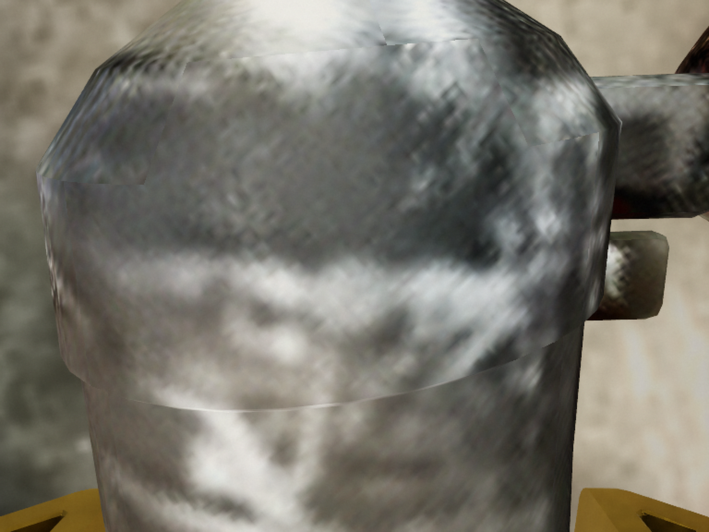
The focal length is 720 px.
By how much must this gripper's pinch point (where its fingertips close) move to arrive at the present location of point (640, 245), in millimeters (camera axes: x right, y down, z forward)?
(38, -35, 1)

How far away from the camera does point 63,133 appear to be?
0.061 m

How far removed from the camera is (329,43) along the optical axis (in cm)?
5.2

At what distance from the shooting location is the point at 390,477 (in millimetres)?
57

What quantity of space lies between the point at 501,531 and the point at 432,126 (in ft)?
0.118

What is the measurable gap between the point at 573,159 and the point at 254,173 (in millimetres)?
25

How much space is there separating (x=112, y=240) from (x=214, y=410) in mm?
15

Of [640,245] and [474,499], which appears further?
[640,245]

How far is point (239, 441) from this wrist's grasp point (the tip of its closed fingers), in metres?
0.043

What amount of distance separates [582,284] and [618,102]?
0.085 feet

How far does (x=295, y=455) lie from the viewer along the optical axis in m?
0.056

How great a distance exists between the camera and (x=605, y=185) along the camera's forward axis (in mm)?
63

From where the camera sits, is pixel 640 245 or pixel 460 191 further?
pixel 640 245

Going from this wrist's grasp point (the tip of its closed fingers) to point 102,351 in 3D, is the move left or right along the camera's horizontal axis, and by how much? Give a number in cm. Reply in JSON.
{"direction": "left", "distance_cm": 2.0}

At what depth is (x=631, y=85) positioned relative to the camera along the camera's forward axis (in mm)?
78

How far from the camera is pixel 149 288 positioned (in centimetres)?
5.3

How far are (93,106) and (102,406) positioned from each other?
0.026 m

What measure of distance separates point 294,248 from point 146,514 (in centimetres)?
2.9

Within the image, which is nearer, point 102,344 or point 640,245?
point 102,344

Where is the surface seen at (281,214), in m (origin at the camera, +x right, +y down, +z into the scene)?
(-0.005, -0.004, 0.049)

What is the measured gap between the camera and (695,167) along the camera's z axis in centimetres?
7.9

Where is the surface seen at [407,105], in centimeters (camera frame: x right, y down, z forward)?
(0.4, -1.1, 5.1)

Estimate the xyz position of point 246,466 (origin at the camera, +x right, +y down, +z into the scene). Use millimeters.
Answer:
(-8, 16, 56)

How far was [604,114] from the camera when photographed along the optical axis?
62 mm
